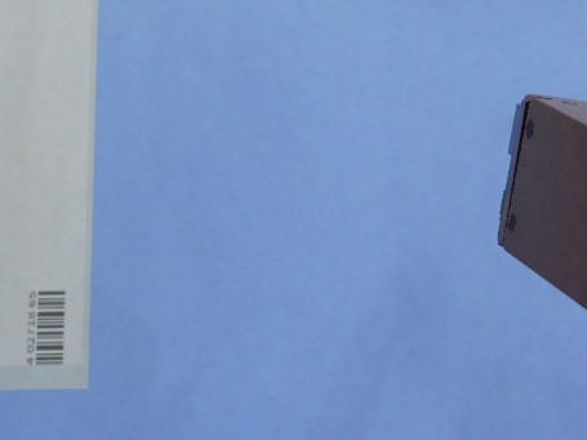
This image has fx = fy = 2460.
Question: Estimate how far the point at [156, 403] lies from the point at [416, 369] in the physical scene. Use cm. Tell me briefly.
Answer: Somewhere around 8.4 cm.

Question: How far from the camera would you say the point at [541, 66] is in cm? Tell me briefly.
Answer: Roughly 82.1 cm from the viewpoint.

Question: what depth is the point at [27, 260] at
Use cm. Answer in a sentence.
Answer: It's roughly 77.9 cm from the lens.

Question: Report the depth value at the point at [156, 403]. Use cm. Tell me briefly.
Answer: Around 76.3 cm.

Question: What's the distance from my viewpoint to the point at [190, 321] in cm? Answer in a sentence.
Answer: I'd say 77.3 cm.

